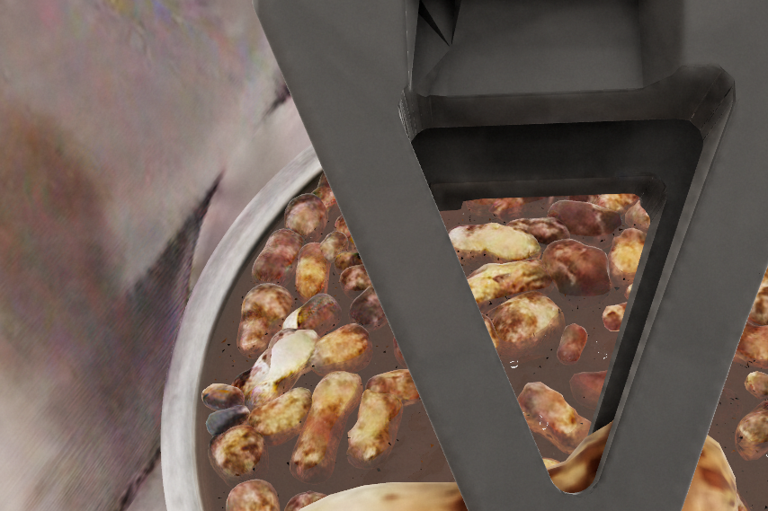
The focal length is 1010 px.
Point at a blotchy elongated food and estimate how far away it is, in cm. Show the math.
Location: (548, 403)
Edge pixels: (522, 392), (575, 420)
Apparent span = sqrt((575 - 522)^2 + (420 - 392)^2) = 60 px
Physical span: about 3.5 cm
Depth = focal length * physical span / apparent span = 1010 * 3.5 / 60 = 58.9 cm
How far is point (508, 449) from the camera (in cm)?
11.3
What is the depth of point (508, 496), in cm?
11.3
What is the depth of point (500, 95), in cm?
11.4
